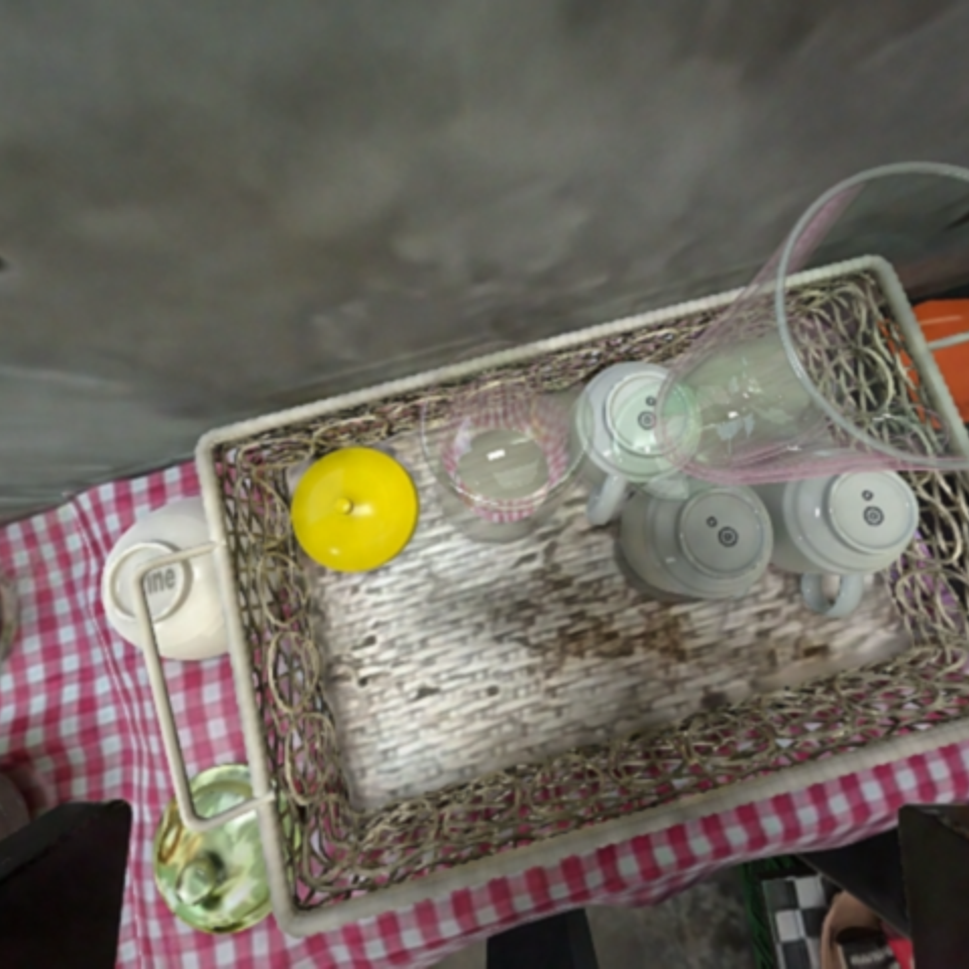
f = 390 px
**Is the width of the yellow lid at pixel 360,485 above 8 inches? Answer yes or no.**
No.

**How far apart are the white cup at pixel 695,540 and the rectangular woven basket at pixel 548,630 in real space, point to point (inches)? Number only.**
4.5

